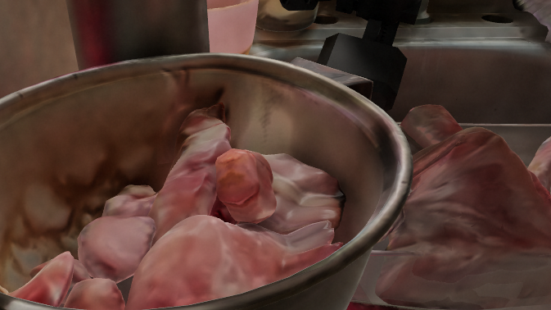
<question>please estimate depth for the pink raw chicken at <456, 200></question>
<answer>32.2 centimeters</answer>
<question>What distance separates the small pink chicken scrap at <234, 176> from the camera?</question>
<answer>18.7 centimeters</answer>
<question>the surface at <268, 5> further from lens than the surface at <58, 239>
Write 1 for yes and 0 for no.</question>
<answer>1</answer>
